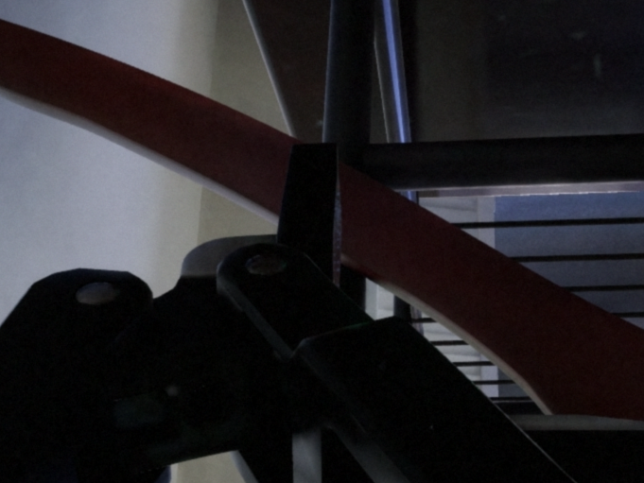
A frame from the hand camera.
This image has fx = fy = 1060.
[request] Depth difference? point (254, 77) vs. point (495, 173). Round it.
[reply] 125 cm
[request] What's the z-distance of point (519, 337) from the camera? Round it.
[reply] 26 cm
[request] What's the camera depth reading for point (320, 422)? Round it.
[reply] 10 cm
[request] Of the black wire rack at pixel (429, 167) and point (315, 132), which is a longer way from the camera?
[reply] point (315, 132)
